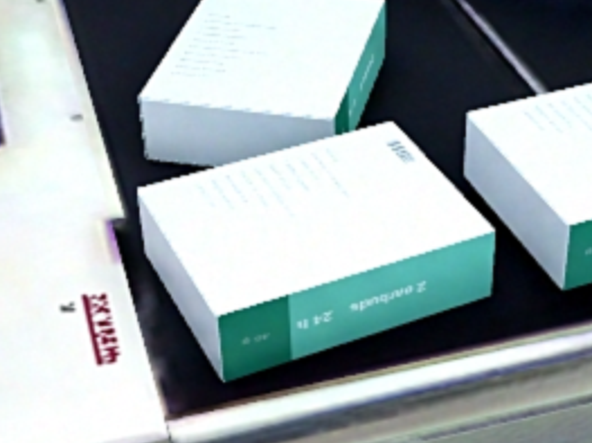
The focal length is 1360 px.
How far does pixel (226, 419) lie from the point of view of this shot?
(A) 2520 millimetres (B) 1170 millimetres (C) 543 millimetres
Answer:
(C)
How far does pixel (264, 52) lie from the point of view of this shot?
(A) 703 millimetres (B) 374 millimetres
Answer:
(A)
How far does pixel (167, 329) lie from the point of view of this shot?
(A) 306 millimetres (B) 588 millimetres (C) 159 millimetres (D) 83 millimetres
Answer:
(B)
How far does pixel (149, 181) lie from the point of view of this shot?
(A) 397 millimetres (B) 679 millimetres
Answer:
(B)
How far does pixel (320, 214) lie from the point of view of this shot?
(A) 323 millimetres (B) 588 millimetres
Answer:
(B)
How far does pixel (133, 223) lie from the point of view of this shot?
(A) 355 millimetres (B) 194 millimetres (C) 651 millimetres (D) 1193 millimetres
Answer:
(C)
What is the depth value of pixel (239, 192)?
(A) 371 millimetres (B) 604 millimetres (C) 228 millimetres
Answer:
(B)
